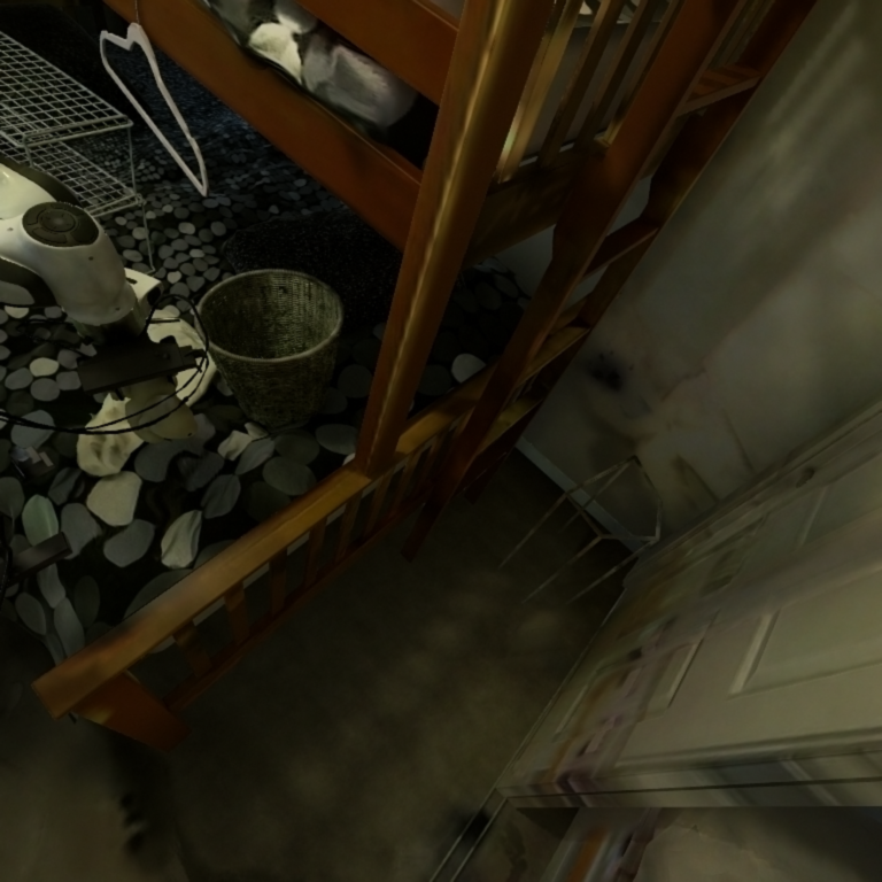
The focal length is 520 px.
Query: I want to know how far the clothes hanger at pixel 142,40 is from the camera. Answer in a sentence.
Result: It's roughly 31.1 inches from the lens.
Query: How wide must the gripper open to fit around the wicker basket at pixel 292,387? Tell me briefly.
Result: Looks like 9.9 inches.
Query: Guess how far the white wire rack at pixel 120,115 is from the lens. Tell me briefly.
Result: Somewhere near 44.5 inches.
